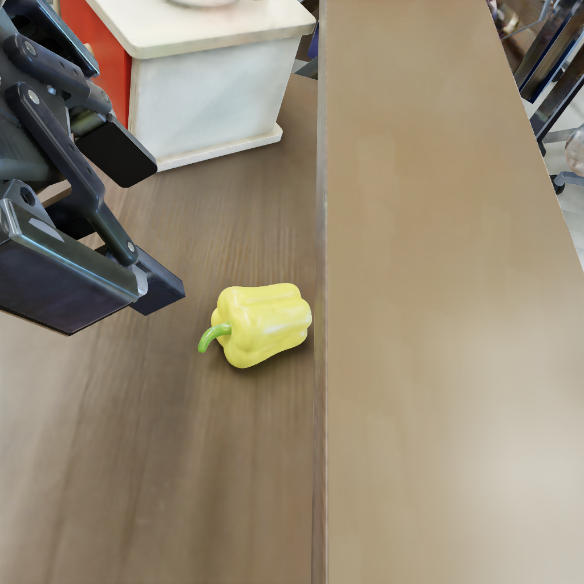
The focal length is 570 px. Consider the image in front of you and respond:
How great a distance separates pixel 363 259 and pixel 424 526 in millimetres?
119

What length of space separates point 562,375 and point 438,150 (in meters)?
0.150

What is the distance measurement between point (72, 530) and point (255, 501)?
0.095 meters

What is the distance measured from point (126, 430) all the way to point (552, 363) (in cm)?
22.5

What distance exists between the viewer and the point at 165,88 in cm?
39.6

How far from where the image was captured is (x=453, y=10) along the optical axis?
468mm

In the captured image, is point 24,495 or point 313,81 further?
point 313,81

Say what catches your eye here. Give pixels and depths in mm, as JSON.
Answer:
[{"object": "yellow bell pepper", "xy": [282, 324], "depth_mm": 349}]

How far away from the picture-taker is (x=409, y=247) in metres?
0.282

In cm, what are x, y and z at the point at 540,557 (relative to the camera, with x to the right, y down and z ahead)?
(8.8, 9.5, 20.4)

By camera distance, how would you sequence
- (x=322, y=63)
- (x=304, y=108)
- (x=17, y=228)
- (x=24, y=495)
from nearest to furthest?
(x=17, y=228) < (x=24, y=495) < (x=322, y=63) < (x=304, y=108)

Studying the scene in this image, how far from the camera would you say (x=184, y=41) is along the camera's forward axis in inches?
14.49

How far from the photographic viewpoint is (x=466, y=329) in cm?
26.0

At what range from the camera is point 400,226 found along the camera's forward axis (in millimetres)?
289

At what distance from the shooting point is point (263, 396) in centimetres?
35.8

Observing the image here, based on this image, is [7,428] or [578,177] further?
[578,177]

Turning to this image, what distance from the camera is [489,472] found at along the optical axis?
0.219 m

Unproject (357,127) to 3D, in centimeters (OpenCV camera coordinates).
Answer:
(3.8, -9.5, 33.0)
